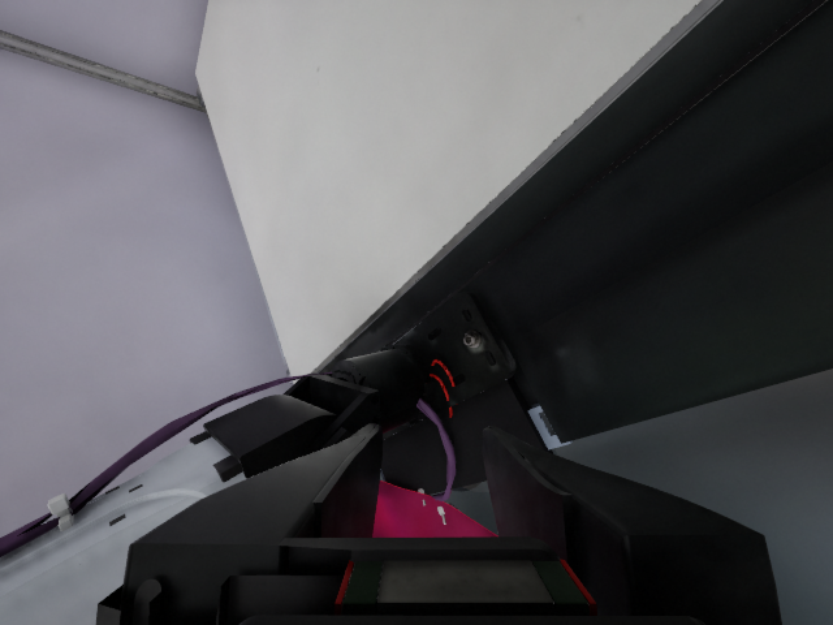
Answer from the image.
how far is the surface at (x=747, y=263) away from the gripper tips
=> It measures 16.4 cm.
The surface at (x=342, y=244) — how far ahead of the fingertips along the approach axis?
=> 21.1 cm along the approach axis.
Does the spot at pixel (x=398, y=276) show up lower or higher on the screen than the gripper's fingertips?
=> In the image, the spot at pixel (x=398, y=276) appears higher than the gripper's fingertips.
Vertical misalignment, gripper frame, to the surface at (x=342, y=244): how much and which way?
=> 16.4 cm up relative to the gripper axis.
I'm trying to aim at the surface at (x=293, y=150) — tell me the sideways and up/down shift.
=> Go 16.3 cm left and 30.4 cm up.
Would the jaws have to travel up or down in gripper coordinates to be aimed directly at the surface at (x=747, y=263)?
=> Move the gripper up.
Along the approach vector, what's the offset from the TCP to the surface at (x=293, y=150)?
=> It's 25.2 cm.
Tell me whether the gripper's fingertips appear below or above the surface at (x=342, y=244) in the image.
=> The gripper's fingertips appear below the surface at (x=342, y=244) in the image.
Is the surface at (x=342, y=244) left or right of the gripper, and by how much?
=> My estimate is 8.7 cm left.
